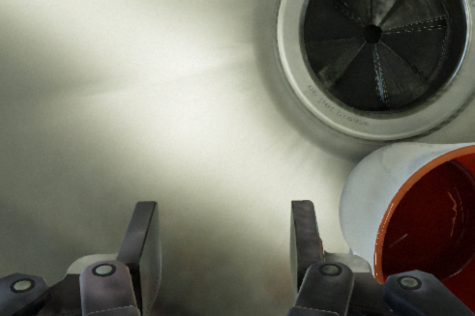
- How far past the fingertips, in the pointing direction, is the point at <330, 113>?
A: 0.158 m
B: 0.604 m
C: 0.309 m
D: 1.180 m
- A
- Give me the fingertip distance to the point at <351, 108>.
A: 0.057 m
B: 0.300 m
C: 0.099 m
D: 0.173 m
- D
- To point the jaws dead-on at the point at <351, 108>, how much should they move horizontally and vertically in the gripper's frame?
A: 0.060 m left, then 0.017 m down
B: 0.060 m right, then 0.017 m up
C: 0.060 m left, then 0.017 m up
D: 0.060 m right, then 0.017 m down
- D
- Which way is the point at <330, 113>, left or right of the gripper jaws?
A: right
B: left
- A
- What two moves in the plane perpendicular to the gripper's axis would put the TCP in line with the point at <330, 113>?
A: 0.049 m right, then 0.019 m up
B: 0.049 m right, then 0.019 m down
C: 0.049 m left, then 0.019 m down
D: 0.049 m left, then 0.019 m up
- B
